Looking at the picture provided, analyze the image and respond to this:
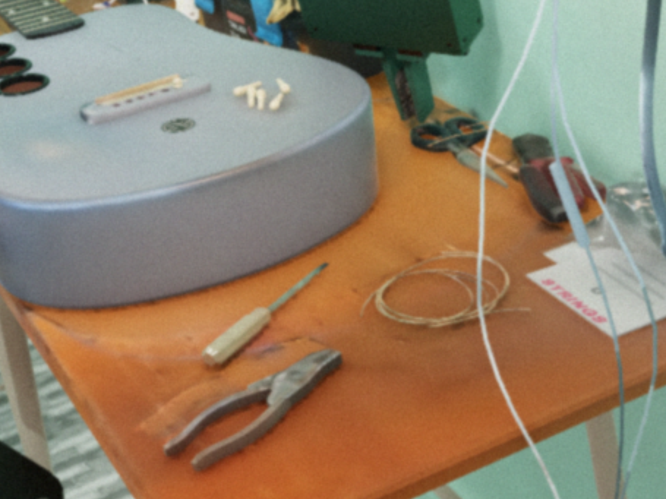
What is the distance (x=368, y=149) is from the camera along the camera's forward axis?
107.6 centimetres

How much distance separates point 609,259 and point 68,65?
0.509 m

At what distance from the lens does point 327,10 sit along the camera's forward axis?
3.782 ft

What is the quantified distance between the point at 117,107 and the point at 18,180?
121mm

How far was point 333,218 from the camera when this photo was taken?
105.2 centimetres

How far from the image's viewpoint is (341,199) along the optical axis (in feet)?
3.457

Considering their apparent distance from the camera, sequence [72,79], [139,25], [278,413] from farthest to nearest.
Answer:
1. [139,25]
2. [72,79]
3. [278,413]

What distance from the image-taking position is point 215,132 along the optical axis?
1040 millimetres

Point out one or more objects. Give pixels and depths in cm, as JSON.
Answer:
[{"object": "pliers", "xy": [281, 392], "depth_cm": 86.2}, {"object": "black handled scissors", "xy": [460, 142], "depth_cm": 118.7}, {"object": "acoustic guitar", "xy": [87, 142], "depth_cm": 104.5}, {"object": "screwdriver", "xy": [264, 316], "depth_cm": 95.1}]

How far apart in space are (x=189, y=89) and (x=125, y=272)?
7.51 inches

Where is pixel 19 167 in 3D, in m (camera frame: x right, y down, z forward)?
(-0.232, -0.061, 1.017)

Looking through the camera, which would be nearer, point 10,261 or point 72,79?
point 10,261

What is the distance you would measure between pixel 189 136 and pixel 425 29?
0.218 meters

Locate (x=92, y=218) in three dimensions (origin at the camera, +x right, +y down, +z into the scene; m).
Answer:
(-0.168, -0.022, 0.962)

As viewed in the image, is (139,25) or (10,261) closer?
(10,261)

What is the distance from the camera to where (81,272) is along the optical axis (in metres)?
0.983

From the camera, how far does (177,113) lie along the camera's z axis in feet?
3.541

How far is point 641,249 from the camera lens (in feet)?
3.228
